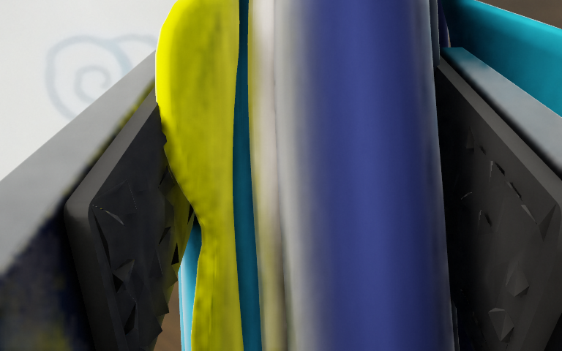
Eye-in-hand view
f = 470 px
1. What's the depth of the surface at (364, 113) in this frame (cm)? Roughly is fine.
Estimated at 4 cm.
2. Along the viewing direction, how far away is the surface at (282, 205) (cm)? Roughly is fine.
The surface at (282, 205) sits about 7 cm away.
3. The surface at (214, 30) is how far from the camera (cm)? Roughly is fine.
Maybe 7 cm.
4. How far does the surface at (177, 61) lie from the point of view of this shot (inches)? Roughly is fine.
2 in, roughly.
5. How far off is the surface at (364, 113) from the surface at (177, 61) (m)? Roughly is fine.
Approximately 0.03 m.
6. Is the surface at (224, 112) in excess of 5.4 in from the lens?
no
